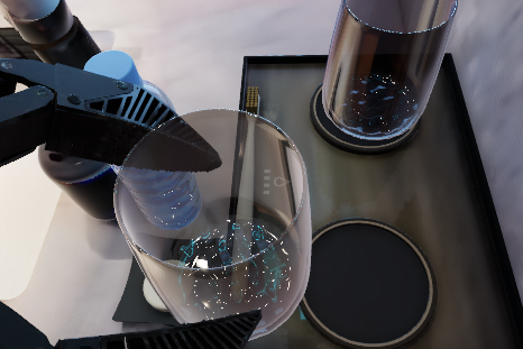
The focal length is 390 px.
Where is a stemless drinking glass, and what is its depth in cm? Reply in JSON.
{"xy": [229, 204], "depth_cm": 22.6}
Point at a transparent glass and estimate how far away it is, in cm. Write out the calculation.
Position in the image: (372, 43)
Edges: (332, 38), (439, 66)
Size in the image = sqrt((439 - 332)^2 + (66 - 38)^2) = 111 px
Physical size: about 7.1 cm
Distance from the camera = focal length * physical size / size in the image = 390 * 7.1 / 111 = 24.9 cm
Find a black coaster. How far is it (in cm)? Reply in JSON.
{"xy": [361, 309], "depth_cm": 24.3}
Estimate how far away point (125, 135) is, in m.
0.169
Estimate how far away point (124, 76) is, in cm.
22.9
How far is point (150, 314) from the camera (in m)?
0.325
